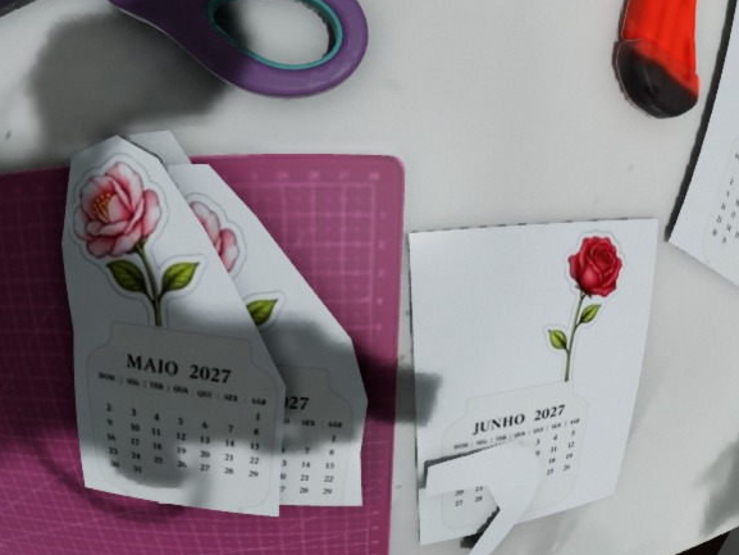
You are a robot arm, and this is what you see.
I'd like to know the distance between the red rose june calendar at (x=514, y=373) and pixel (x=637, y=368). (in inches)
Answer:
2.7 inches
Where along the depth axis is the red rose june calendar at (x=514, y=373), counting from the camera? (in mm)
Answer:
181 millimeters
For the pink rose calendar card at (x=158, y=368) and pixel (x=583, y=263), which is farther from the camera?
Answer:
pixel (x=583, y=263)
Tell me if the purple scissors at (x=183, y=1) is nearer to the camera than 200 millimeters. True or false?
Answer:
true
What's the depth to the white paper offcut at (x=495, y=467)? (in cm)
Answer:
19.0 centimeters
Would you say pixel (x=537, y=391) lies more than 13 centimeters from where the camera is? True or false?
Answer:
true
